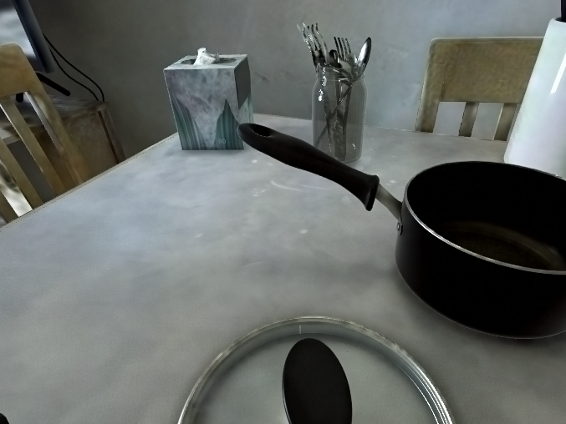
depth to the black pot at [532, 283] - 8.5 inches
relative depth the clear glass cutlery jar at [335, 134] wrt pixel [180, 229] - 3.5 inches
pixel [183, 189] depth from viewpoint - 19.1 inches
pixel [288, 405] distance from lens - 6.6 inches
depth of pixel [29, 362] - 10.5 inches
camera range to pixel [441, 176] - 13.6 inches
